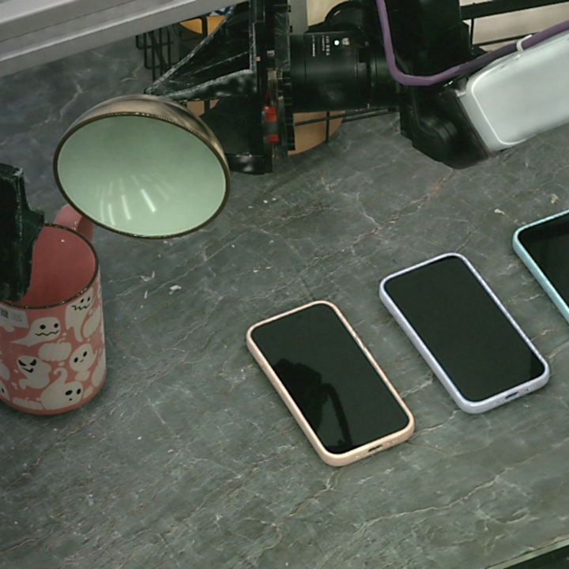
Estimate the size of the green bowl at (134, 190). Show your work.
Actual span ≈ 12.4 cm
Opposite edges: (53, 167), (228, 167)
Span in the image = 228 − 53 = 175 px
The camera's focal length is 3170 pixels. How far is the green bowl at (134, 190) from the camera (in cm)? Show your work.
Depth = focal length × actual span ÷ span in the image = 3170 × 12.4 ÷ 175 = 224.6 cm
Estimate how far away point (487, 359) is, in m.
2.400
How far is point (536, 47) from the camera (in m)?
2.142
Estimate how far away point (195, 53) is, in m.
2.241
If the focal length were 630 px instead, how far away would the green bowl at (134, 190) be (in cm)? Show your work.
Depth = focal length × actual span ÷ span in the image = 630 × 12.4 ÷ 175 = 44.6 cm
